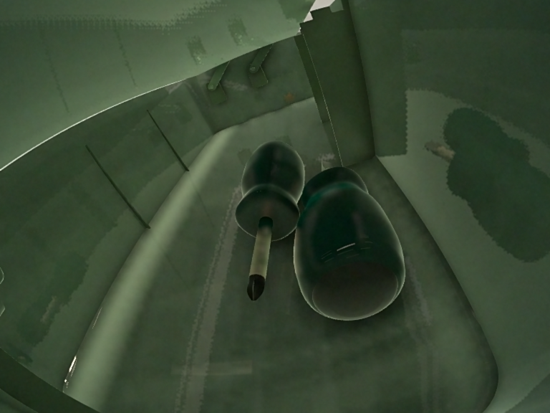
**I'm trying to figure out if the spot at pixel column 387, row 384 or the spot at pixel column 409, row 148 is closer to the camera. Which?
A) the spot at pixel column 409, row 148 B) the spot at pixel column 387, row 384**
B

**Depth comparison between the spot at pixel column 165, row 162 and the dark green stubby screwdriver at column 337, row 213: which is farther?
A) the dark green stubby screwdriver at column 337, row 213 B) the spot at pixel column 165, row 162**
B

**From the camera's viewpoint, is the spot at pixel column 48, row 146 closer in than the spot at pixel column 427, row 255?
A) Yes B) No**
B

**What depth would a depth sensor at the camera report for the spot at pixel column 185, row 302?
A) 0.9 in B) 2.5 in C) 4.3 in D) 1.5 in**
C

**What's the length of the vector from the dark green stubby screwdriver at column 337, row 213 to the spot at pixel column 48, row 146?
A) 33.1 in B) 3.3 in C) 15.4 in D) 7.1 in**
D

